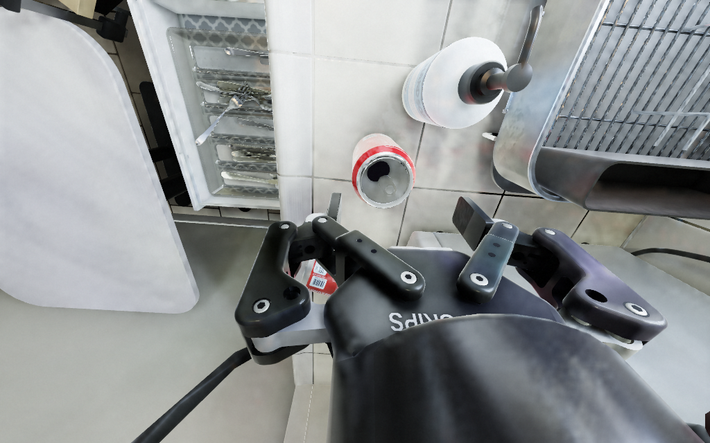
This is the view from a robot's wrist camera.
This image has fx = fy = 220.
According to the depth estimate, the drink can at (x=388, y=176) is 0.21 metres from the camera.
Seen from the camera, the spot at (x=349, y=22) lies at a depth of 0.25 metres.
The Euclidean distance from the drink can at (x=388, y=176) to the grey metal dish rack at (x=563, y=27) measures 0.18 metres.
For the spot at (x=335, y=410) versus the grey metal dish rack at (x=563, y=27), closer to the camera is the spot at (x=335, y=410).
